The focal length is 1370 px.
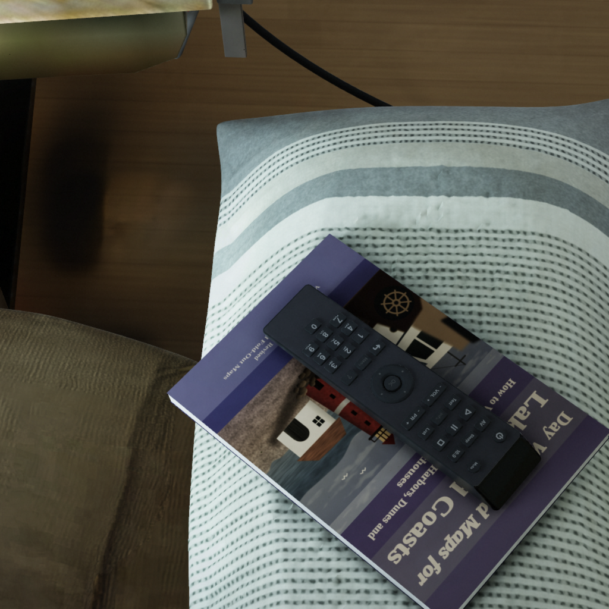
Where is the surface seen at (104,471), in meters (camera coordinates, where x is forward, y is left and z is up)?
(1.046, 0.153, -0.128)

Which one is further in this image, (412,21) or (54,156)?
(412,21)

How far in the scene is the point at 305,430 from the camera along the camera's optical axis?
850 mm

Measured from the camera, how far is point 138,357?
3.664 ft

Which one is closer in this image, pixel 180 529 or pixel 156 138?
pixel 180 529

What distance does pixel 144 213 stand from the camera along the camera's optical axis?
1.80m

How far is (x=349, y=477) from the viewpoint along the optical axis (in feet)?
2.73

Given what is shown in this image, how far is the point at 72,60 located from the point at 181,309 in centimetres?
68.2

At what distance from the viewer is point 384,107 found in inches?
40.69

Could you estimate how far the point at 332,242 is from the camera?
91.9 centimetres

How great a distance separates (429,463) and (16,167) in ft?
3.37

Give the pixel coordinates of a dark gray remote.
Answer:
(494, 462)

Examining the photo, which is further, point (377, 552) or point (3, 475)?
point (3, 475)

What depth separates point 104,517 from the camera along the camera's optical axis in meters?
1.03

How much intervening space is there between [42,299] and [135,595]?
2.604 ft

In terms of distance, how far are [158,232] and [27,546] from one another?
81.2 cm

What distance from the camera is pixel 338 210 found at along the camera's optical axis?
37.13 inches

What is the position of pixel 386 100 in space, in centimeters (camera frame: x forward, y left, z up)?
(190.2, -11.3, 28.3)
